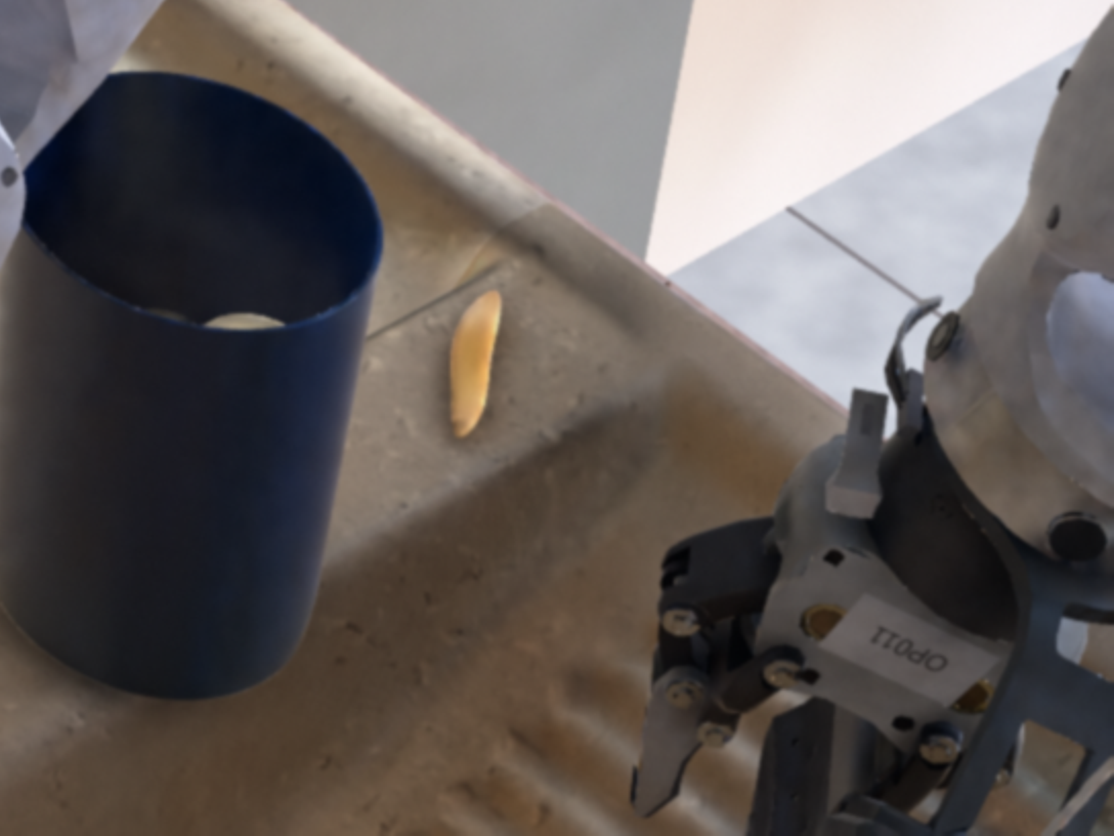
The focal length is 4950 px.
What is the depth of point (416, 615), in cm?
145.9
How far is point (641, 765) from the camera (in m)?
1.187
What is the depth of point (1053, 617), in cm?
108.0
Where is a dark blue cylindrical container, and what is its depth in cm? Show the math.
Pixel: (115, 570)
Endpoints: (108, 685), (224, 84)
Size in pixels = √((224 − 108)² + (685 − 84)²) = 612 px
Physical size ≈ 16.9 cm
Depth = focal length × physical size ÷ size in pixels = 4950 × 16.9 ÷ 612 = 136.7 cm
